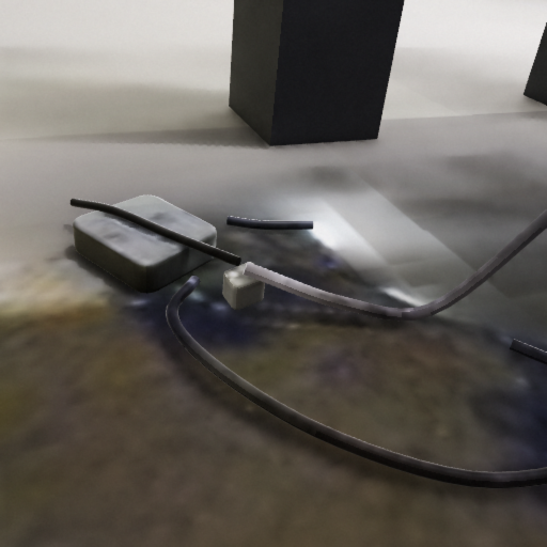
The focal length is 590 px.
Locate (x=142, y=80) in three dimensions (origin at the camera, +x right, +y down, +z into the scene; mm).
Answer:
(-184, -271, 823)

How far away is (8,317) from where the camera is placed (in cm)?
36.8

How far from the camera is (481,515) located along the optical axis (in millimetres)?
279

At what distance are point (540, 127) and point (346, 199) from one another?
0.411 meters

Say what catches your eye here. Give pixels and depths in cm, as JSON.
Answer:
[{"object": "flat grey box", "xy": [133, 235], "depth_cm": 41.7}]

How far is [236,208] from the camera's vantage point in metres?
0.521

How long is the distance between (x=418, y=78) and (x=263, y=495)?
859 mm

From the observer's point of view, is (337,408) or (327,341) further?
(327,341)

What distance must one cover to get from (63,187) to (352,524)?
0.391 meters

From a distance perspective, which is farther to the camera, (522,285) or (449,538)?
(522,285)

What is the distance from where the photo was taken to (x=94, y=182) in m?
0.540

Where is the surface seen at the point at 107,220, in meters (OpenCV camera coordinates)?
(-0.122, -0.039, 0.432)

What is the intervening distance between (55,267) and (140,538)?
0.227 m

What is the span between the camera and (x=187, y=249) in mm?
412

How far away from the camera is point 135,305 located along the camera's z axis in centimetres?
39.1

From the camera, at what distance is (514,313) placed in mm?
423

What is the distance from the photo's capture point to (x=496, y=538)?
0.269m

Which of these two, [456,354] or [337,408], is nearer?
[337,408]
